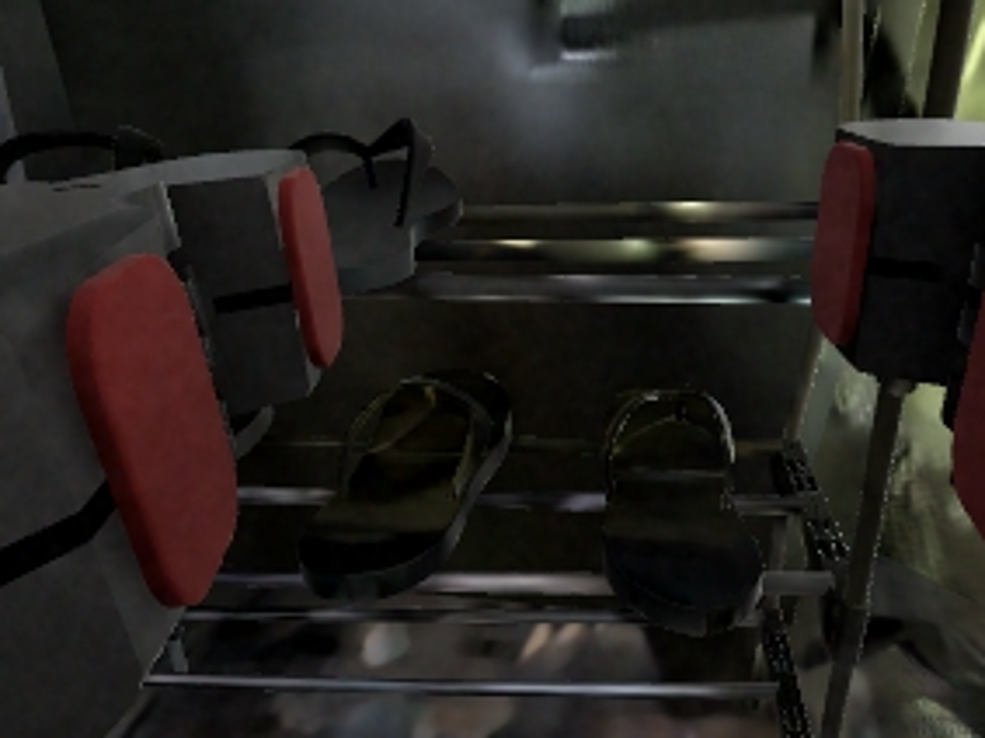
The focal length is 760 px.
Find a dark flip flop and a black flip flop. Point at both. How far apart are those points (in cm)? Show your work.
Dark flip flop: at (436, 415), depth ~ 58.2 cm
Black flip flop: at (663, 576), depth ~ 39.7 cm
Gap in the image plane ~ 17.6 cm
Depth gap = 58.2 - 39.7 = 18.5 cm
Total distance = sqrt(gap in the image plane**2 + depth gap**2) = sqrt(17.6**2 + 18.5**2) = 25.5 cm
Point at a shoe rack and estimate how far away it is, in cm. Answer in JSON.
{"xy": [850, 583], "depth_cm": 40.5}
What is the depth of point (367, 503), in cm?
46.7
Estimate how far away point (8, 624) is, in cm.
6.0
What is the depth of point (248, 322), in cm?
12.8
